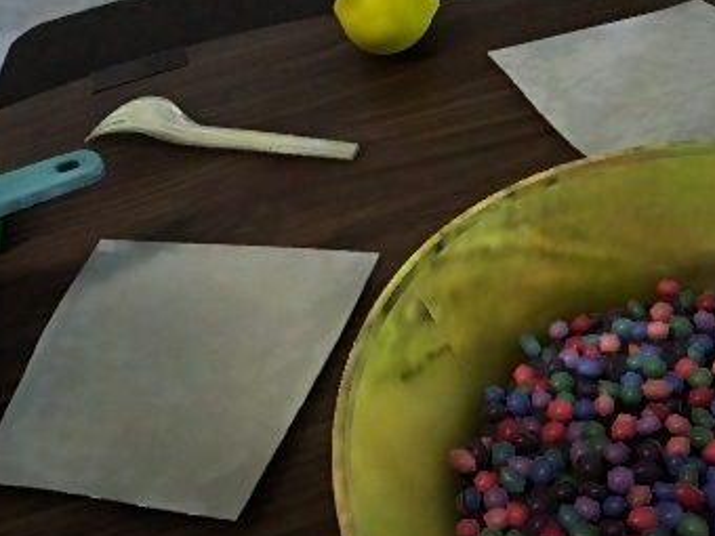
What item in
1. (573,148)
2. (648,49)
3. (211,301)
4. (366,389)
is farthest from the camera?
(648,49)

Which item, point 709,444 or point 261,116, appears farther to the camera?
point 261,116

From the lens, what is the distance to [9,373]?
30.4 centimetres

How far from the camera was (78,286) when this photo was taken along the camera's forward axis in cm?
32.9

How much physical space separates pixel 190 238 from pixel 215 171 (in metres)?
0.05

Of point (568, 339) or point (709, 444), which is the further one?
point (568, 339)

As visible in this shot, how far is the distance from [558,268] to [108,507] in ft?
0.50

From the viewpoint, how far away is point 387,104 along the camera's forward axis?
39.2cm

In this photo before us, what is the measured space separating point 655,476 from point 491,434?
4.1cm

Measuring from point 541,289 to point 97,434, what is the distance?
149 millimetres

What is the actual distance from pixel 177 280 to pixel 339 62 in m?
0.17

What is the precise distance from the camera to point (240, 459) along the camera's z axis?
0.25 metres

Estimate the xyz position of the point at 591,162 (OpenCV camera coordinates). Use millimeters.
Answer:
(65, -29, 222)

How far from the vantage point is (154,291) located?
12.56 inches

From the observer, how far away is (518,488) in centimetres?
19.2

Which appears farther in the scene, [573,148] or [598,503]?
[573,148]

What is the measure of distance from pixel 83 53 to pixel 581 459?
1.29 metres

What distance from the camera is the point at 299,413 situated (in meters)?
0.26

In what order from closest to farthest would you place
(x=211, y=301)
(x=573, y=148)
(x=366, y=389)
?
1. (x=366, y=389)
2. (x=211, y=301)
3. (x=573, y=148)

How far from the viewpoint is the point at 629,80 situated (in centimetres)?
36.1

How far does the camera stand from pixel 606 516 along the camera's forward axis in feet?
0.61

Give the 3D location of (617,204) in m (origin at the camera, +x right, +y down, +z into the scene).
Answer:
(0.073, -0.018, 0.227)

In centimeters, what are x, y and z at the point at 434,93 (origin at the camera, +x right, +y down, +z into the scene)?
(3.7, -8.4, 39.1)
